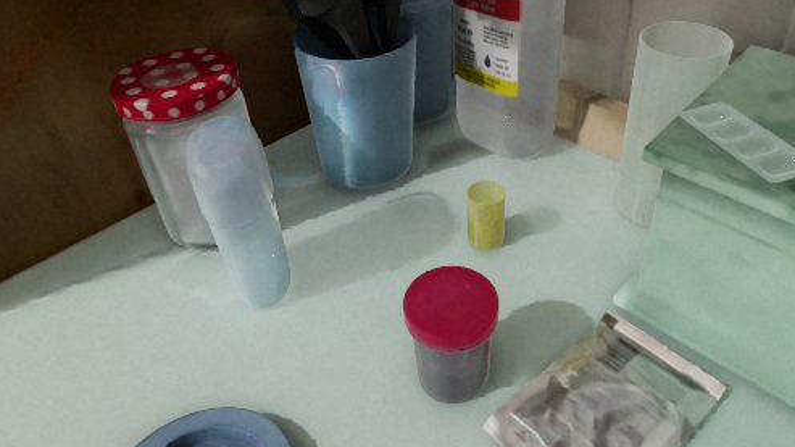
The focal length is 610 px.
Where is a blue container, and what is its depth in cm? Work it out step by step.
Pixel: (379, 118)
Endpoints: (308, 111), (414, 98)
Span in the image = √((414 - 308)² + (111 - 98)²) = 107 px
Real span ≈ 7.8 cm
Depth = focal length · real span / span in the image = 610 · 7.8 / 107 = 44.5 cm
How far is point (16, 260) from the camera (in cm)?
45.0
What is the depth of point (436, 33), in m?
0.50
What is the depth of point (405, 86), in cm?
43.6
